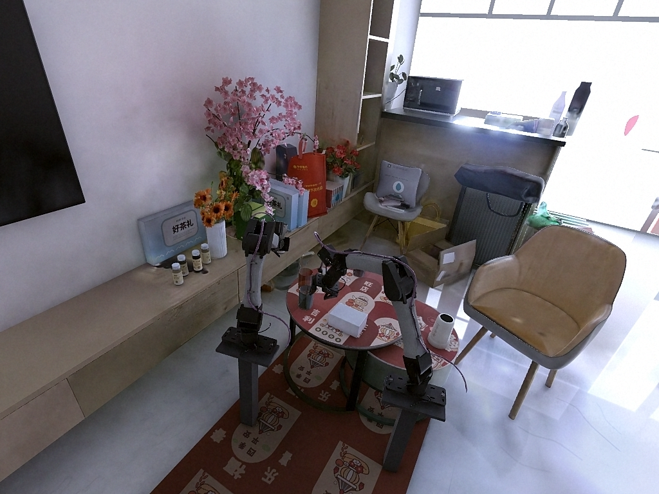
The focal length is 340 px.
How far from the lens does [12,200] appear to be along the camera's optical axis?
3.621 ft

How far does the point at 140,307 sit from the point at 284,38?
5.704 feet

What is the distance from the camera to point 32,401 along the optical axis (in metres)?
1.038

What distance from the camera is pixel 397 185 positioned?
2719 millimetres

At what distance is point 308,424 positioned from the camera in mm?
1473

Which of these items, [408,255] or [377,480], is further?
[408,255]

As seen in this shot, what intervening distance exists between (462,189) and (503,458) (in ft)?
6.060

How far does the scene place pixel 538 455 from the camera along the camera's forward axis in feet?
4.695

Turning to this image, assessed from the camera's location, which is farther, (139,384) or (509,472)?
(139,384)

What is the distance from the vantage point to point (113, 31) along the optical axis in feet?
4.119

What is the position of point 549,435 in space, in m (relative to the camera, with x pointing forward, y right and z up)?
(1.511, 0.990, -0.851)

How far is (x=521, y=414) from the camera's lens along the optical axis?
1594mm

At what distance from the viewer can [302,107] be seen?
95.63 inches

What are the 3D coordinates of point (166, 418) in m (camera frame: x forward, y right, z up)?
(1.456, -0.708, -0.745)

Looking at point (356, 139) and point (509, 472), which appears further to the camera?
point (356, 139)

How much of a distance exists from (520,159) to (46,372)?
2899 millimetres

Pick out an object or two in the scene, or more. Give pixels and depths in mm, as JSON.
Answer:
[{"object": "armchair", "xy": [558, 267], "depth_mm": 1688}, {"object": "wooden furniture", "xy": [124, 356], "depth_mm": 1285}, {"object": "gift box", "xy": [175, 232], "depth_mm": 1714}]

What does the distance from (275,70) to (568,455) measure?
2.488 m
